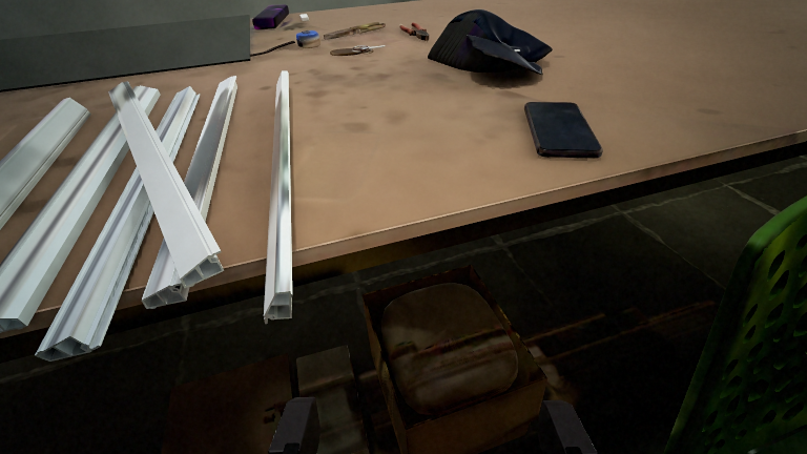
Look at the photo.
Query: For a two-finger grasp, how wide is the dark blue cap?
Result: 0.097 m
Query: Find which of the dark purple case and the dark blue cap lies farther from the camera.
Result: the dark purple case
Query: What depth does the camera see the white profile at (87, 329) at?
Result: 0.255 m
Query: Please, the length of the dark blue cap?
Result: 0.176 m
